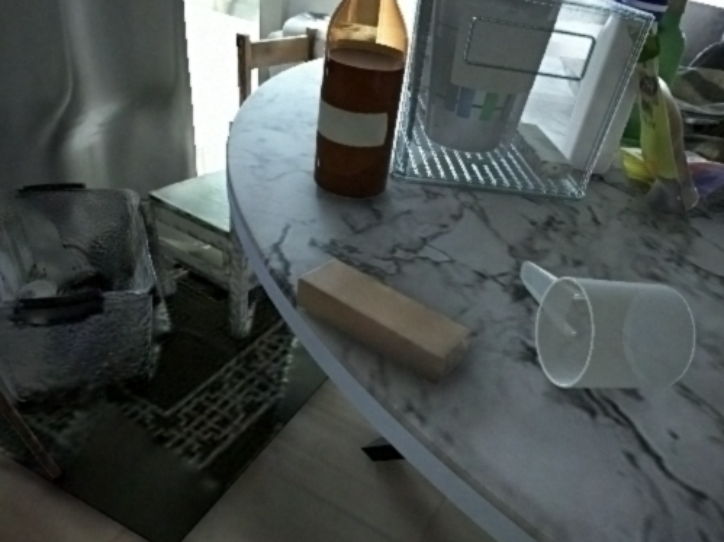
### If you stretched a string from the brown sauce bottle @ 363,116 straight to point 153,347, how long would it be? Tell me briefly.
The vector from the brown sauce bottle @ 363,116 to point 153,347 has a length of 110.9 centimeters.

### depth check: the storage box @ 84,325 beyond the wooden block @ 435,348?
Yes

### Range to the brown sauce bottle @ 363,116? Tell me briefly.
The distance between the lens and the brown sauce bottle @ 363,116 is 32.8 centimeters.

